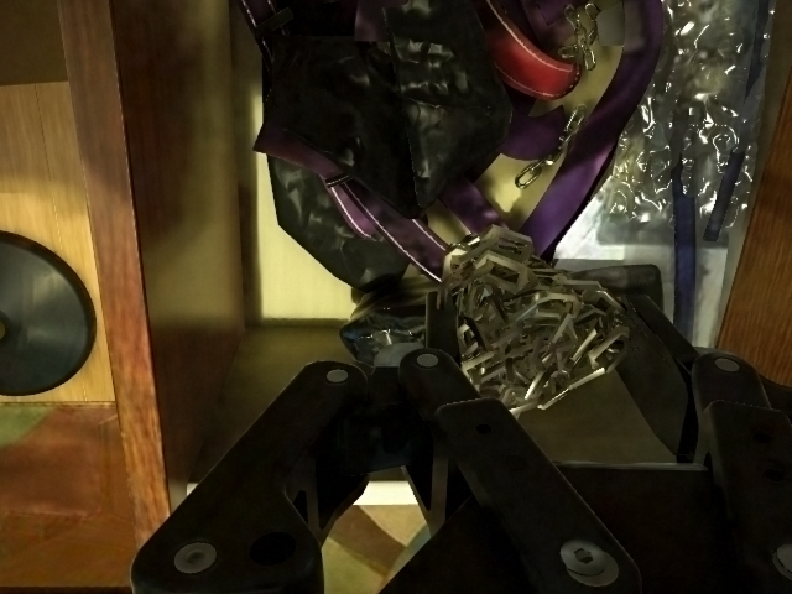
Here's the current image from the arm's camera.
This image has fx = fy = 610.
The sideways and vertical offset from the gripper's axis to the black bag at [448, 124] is 1.5 centimetres left and 3.3 centimetres up.
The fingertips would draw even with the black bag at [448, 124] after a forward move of 17.1 centimetres.
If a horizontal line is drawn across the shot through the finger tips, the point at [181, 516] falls below it.
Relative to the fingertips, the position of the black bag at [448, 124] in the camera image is higher.
